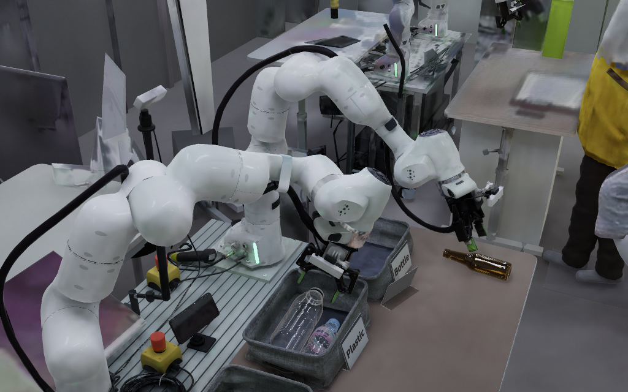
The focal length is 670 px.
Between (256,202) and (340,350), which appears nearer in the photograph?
(340,350)

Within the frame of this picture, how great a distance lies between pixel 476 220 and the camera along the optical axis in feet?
6.095

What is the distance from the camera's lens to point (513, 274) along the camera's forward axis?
6.167 feet

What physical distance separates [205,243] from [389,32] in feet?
5.493

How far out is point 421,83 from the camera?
359.3 cm

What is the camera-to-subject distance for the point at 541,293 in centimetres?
318.1

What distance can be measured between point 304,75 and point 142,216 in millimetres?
684

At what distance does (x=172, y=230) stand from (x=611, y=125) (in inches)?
87.39

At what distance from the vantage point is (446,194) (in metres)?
1.781

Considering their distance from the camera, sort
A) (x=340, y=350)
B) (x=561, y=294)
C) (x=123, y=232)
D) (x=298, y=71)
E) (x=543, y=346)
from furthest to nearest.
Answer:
(x=561, y=294) → (x=543, y=346) → (x=298, y=71) → (x=340, y=350) → (x=123, y=232)

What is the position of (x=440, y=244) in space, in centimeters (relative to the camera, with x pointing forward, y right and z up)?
(200.9, 38.2, -14.5)

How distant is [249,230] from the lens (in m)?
2.081

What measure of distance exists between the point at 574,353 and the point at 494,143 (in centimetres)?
108.7

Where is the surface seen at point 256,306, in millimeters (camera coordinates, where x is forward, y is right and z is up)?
(1976, -170, -328)

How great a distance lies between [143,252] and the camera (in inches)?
100.43

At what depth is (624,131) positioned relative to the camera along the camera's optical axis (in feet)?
9.183

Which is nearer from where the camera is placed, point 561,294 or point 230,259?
point 230,259
